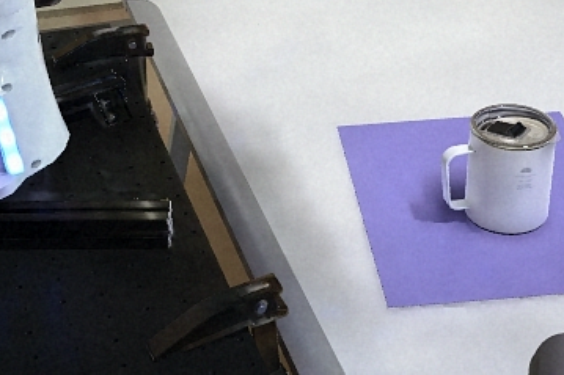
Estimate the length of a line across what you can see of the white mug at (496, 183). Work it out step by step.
True size ≈ 10.9 cm
Endpoints: (441, 173), (549, 193)
Size in the image = √((549 − 441)² + (193 − 173)²) = 110 px
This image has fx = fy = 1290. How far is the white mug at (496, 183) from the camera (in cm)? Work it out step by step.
Distance from the camera = focal length × true size ÷ size in the image = 1290 × 10.9 ÷ 110 = 127.8 cm
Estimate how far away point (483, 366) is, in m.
1.10
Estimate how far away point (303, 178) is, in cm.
136.0
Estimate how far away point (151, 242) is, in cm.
107.5
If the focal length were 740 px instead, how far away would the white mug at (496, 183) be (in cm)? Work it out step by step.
Distance from the camera = focal length × true size ÷ size in the image = 740 × 10.9 ÷ 110 = 73.3 cm
